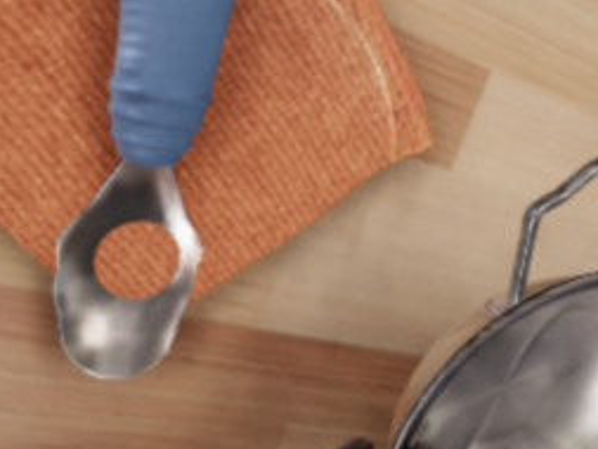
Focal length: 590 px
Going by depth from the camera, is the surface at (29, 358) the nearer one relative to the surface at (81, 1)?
no
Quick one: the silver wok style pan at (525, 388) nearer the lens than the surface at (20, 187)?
no
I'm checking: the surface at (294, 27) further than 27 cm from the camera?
no
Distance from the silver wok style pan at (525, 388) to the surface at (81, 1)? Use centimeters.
Measured point to point, the surface at (81, 1) and the silver wok style pan at (525, 388) are 14.6 cm apart.
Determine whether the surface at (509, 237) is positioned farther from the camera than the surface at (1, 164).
yes
